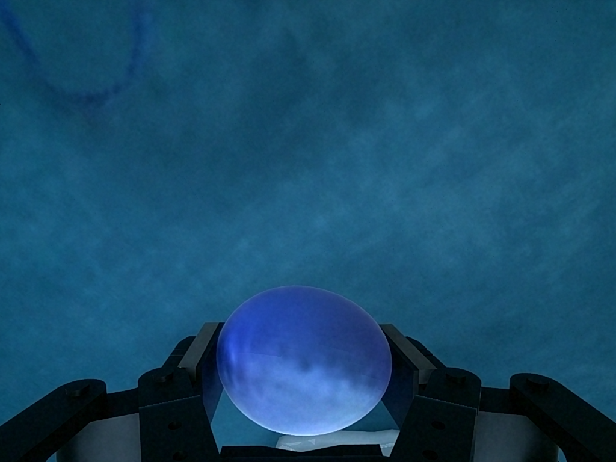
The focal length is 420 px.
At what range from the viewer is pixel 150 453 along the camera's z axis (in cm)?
7.0

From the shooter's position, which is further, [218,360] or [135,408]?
[218,360]

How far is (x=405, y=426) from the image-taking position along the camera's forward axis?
7.8 cm

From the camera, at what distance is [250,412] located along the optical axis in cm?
12.2

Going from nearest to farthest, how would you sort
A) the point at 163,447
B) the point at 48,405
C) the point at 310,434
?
1. the point at 163,447
2. the point at 48,405
3. the point at 310,434

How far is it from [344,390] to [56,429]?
2.60 inches

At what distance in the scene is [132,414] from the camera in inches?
3.90

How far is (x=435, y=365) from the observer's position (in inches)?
4.86

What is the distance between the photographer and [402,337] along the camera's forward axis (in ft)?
0.44

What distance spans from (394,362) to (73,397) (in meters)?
0.08

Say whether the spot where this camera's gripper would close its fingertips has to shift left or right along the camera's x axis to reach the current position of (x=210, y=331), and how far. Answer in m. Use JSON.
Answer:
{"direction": "left", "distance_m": 0.029}

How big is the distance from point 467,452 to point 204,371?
0.07 metres

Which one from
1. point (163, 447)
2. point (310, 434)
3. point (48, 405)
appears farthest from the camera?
point (310, 434)

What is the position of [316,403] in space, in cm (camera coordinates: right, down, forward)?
(0.2, 4.5, 11.1)

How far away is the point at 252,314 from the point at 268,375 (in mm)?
18

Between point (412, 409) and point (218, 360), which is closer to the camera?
point (412, 409)

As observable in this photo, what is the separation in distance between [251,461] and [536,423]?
0.06 m

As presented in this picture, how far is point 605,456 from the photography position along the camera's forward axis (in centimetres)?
7.7

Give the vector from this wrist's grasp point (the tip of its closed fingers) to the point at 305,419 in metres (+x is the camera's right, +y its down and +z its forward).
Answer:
(0.002, 0.009, -0.034)

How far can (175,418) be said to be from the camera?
80 mm

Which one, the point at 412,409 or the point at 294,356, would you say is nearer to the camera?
the point at 412,409

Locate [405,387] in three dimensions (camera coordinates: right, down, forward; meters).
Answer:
(0.027, 0.043, 0.118)

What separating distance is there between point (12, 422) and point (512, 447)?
0.363 ft

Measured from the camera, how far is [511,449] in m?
0.10

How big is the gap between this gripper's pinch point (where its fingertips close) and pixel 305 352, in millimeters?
41

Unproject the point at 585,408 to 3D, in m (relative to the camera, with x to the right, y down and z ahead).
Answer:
(0.061, 0.039, 0.093)
